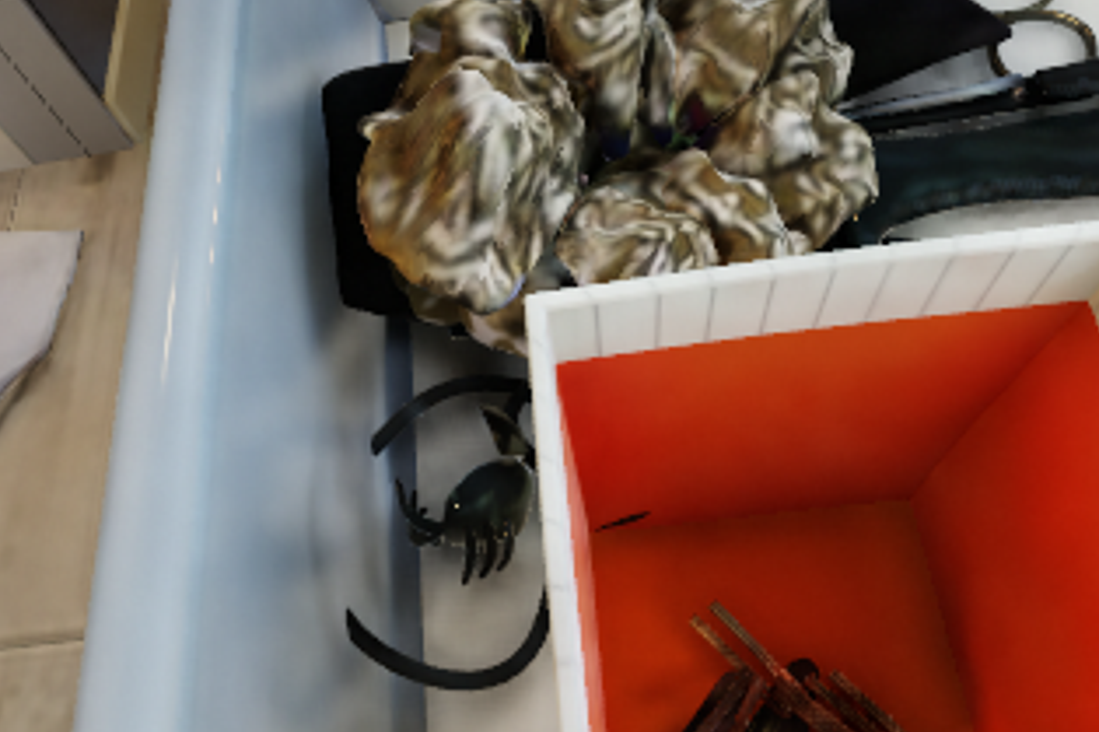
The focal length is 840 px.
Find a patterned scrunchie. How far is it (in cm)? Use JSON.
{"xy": [537, 176], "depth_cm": 14.7}
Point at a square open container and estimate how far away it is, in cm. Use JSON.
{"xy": [1055, 534], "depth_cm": 11.8}
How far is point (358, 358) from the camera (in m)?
0.187
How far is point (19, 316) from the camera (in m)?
1.032
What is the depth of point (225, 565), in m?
0.125
